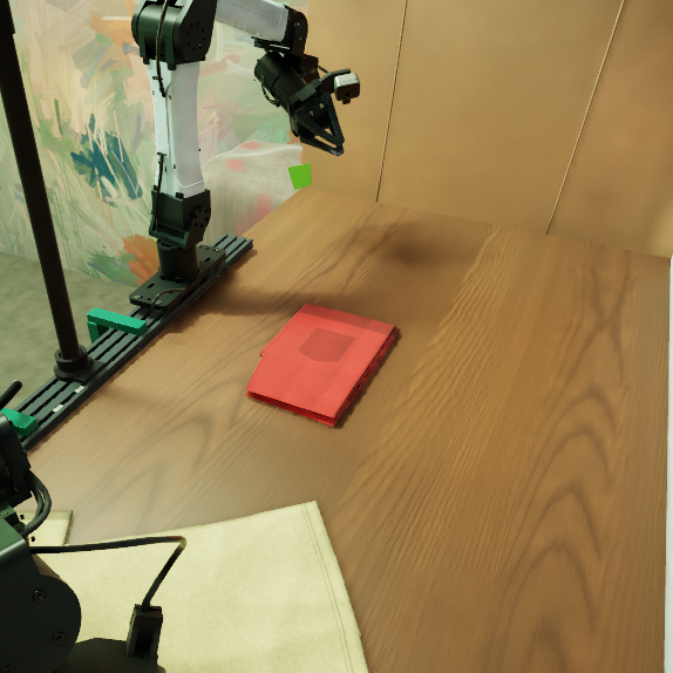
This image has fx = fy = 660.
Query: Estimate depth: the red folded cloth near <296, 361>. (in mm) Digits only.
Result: 952
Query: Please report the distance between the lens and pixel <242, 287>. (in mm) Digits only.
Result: 1154
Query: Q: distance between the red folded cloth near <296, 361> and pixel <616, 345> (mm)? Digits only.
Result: 506
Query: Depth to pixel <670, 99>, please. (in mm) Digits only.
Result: 1138
